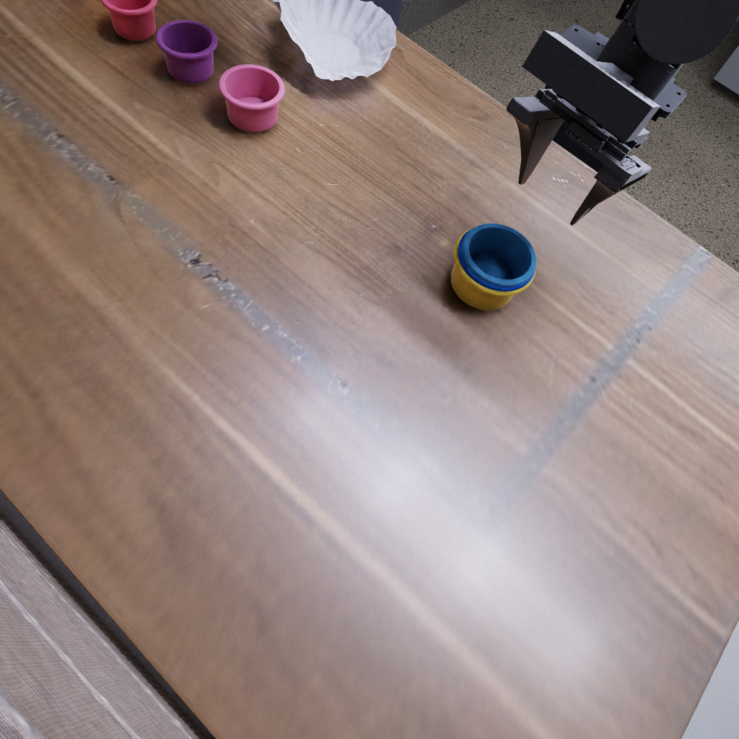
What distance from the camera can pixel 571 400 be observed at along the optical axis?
57.7 cm

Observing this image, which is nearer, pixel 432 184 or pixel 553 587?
pixel 553 587

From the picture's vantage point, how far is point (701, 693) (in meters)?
0.468

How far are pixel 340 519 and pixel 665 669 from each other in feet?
0.966

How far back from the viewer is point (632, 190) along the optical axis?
2056 mm

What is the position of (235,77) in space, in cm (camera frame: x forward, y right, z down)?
(66.6, -15.5, -33.8)

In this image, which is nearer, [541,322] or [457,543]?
[457,543]

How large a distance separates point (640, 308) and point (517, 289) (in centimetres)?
17.8

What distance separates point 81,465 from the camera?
47.4 cm

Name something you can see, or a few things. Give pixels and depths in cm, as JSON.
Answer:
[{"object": "white coffee filter", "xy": [359, 48], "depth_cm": 77.6}, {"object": "purple cup", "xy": [176, 40], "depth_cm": 69.6}, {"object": "pink cup", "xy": [261, 84], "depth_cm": 68.2}]

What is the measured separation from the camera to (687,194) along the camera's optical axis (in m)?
2.091

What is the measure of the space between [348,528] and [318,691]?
121 millimetres

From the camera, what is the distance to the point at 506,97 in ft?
7.167

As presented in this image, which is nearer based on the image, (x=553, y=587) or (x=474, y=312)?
(x=553, y=587)

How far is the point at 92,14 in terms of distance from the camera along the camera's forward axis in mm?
729

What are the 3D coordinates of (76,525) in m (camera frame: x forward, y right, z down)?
(0.453, -0.231, 0.123)

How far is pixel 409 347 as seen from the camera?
0.576m

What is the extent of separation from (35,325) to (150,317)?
0.326 ft
